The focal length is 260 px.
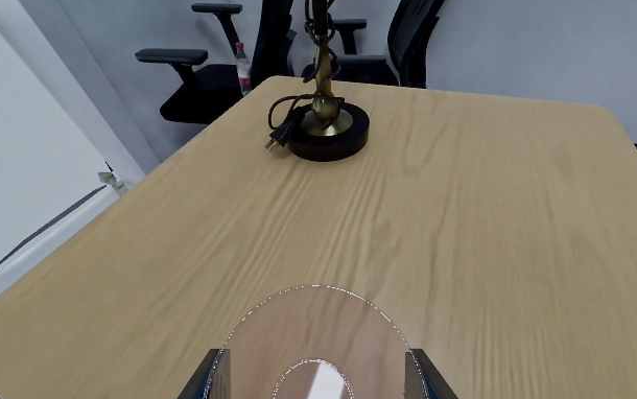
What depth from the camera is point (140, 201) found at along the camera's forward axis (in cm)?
32.9

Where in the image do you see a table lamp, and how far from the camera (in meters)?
(315,127), 0.361 meters

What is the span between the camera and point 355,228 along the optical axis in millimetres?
278

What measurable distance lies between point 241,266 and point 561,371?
0.26 m

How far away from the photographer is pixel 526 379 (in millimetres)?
181

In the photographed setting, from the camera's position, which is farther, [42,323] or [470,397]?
[42,323]

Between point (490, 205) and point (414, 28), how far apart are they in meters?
0.94

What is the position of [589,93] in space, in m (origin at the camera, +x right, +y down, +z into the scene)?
(1.256, -0.493, 1.221)

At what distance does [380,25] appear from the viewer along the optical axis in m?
1.33

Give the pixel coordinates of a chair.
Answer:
[215,94]

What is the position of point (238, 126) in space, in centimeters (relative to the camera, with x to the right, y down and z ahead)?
(-14.0, -12.7, 44.2)

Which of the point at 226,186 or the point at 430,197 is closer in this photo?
the point at 430,197

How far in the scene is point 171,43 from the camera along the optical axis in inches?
48.85

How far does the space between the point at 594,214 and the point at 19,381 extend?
0.54 meters

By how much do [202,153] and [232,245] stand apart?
196 millimetres

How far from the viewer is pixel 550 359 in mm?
188

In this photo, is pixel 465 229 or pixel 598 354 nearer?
pixel 598 354

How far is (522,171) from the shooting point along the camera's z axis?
321mm

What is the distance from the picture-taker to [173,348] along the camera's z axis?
0.21 m
